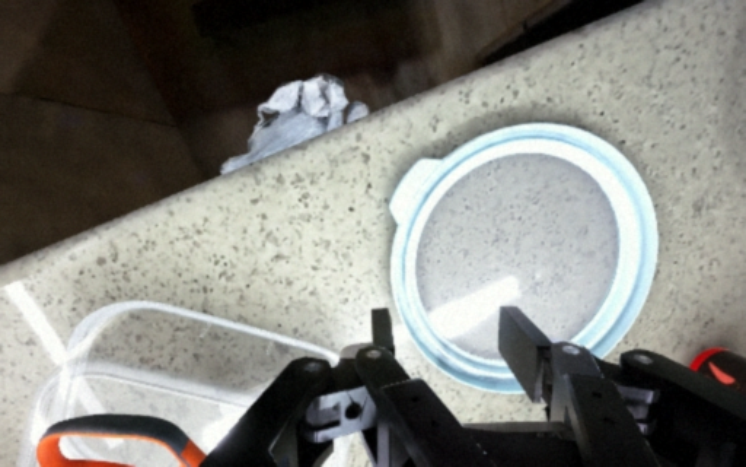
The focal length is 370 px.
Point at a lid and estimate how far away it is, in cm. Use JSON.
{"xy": [504, 222], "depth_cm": 25.7}
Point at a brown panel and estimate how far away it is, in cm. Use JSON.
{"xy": [558, 6], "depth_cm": 69.3}
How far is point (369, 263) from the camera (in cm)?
25.5
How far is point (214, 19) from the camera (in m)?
0.88
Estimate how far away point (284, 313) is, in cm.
25.5
